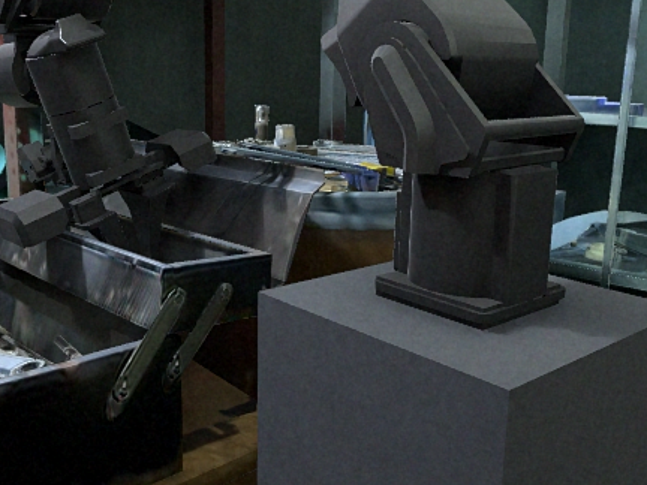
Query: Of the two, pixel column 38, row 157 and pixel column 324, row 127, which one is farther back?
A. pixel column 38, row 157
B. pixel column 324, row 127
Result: B
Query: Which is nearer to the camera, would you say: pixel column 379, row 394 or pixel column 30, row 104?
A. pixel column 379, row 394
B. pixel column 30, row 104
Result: A
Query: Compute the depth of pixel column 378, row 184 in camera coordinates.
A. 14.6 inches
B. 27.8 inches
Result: B
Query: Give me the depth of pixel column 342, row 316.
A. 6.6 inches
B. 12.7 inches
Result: B
